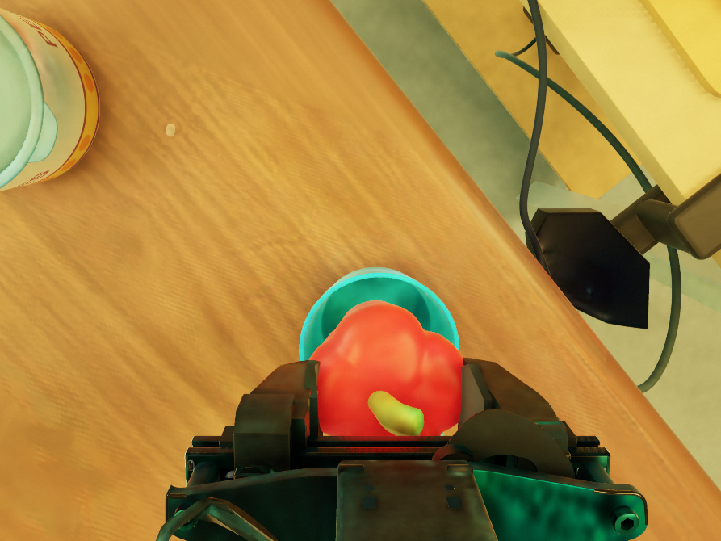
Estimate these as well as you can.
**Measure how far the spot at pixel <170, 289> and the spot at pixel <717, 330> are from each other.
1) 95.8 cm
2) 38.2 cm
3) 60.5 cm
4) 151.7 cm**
1

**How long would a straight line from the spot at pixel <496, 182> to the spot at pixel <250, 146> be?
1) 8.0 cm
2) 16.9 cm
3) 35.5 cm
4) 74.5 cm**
4

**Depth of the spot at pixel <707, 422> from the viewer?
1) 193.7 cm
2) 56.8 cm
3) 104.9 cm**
3

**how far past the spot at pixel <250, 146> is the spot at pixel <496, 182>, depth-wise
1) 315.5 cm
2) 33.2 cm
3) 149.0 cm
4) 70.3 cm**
4

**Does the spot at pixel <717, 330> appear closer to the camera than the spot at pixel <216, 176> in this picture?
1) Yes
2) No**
2

